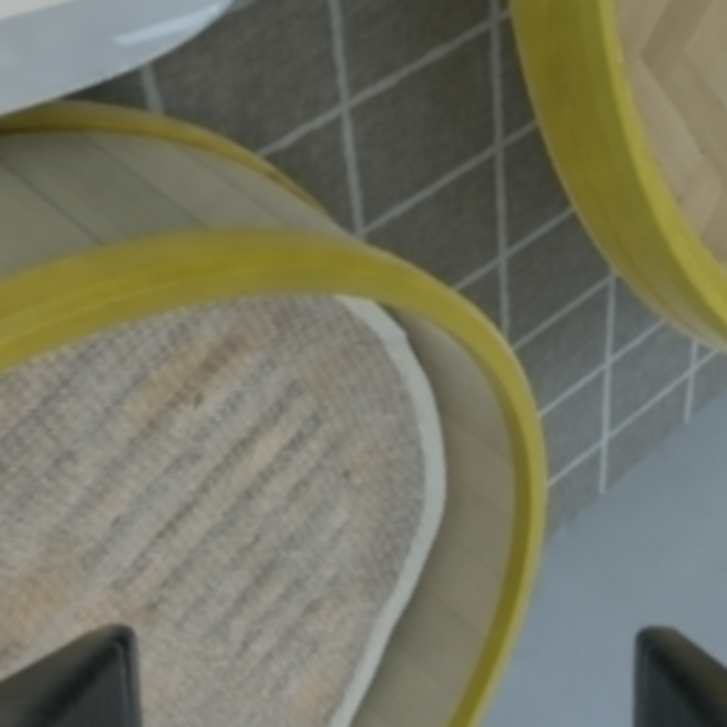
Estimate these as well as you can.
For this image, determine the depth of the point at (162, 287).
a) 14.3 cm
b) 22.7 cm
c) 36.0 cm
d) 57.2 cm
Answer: b)
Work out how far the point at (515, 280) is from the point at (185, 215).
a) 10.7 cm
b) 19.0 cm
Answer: b)
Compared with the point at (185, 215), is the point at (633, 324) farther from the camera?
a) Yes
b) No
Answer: a)
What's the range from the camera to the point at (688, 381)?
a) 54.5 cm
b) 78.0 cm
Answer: a)
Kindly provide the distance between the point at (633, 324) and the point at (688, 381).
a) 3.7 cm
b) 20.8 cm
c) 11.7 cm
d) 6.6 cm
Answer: d)
